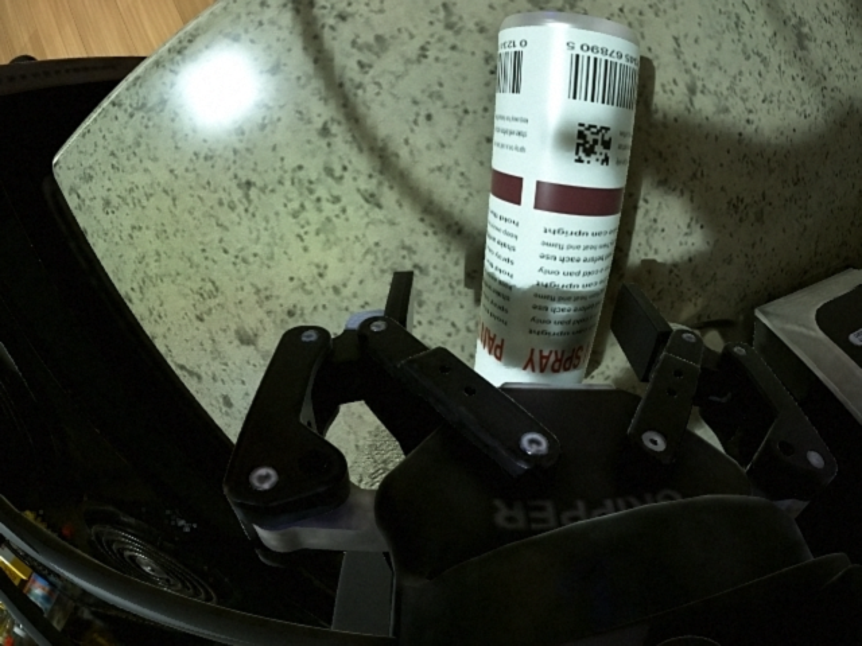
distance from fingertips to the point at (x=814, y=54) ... 22.0cm.
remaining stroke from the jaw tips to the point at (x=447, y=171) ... 3.6cm.
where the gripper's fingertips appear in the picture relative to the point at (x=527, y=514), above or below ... Above.
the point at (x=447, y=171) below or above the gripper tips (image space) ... Above.
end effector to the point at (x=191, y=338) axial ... 3.4cm.
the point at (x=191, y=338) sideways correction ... Left: 18.1cm.
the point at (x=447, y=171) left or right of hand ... Left.
